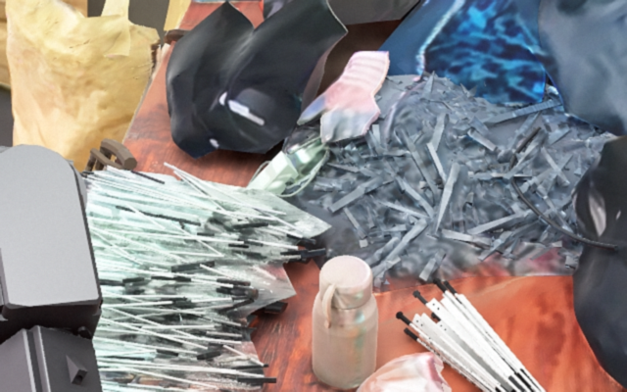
How far back from the lens is the spot at pixel (346, 173)? Reply in plain English.
Measured from the camera, the spot at pixel (346, 173) is 1.93 m away.
3.8 m — is the beige flask @ (343, 353) closer than that to the camera?
yes
Is the black bag @ (213, 69) further away from the camera than the spot at pixel (339, 283)?
yes
the camera and the spot at pixel (333, 252) more than 1 m apart?
yes
